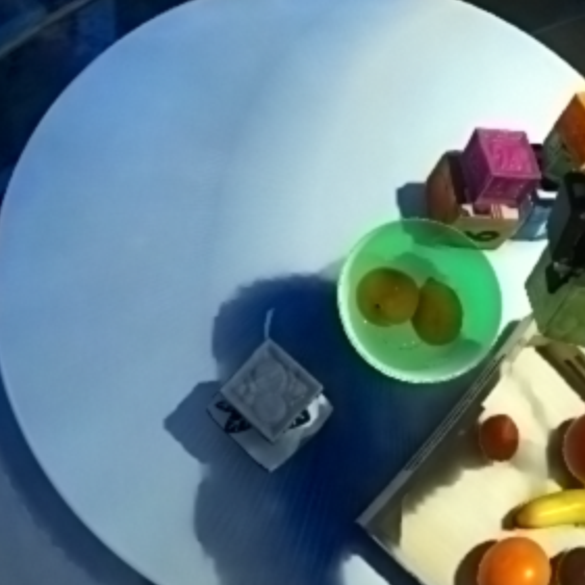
From this vantage point, how far off is the grey block at pixel (261, 402) in mm? Number only.

343

Estimate the distance from the camera to point (517, 159). Answer in mm. Number only.

420

Point (344, 388) is how far from the camera in mm? Number only.

475

How far away from the viewer does point (484, 500) sit in mm? Number only.

437

